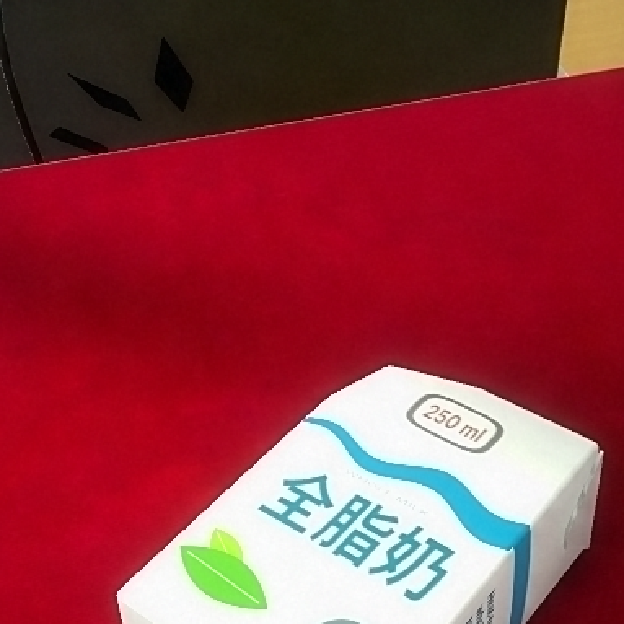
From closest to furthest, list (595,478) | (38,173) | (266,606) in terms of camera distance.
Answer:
(266,606), (595,478), (38,173)

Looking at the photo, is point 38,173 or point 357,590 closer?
point 357,590

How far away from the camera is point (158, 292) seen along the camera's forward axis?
43.8cm

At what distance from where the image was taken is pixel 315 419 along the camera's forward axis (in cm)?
33.5

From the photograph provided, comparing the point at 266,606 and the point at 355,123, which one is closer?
the point at 266,606

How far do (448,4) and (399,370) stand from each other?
462 mm

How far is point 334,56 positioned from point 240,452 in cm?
43.4

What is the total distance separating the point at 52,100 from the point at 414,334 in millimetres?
388

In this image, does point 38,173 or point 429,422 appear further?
point 38,173

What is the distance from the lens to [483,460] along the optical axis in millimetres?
322

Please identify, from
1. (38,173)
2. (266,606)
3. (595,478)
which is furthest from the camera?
(38,173)

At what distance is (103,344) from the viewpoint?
1.371ft

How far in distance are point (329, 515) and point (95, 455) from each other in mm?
99

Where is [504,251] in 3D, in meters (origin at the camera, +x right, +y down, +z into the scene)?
(0.066, -0.021, 0.453)

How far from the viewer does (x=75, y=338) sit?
16.55 inches

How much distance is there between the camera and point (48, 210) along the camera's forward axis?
1.555 ft

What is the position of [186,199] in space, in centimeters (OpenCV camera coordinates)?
(-4.6, -4.2, 47.8)

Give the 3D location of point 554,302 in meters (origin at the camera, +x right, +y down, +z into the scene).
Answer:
(0.079, -0.003, 0.432)

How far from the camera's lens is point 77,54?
0.72 m

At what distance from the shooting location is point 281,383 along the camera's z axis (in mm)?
404

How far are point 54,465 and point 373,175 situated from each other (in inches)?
6.96

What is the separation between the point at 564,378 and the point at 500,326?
0.03 m

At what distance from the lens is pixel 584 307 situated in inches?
16.93
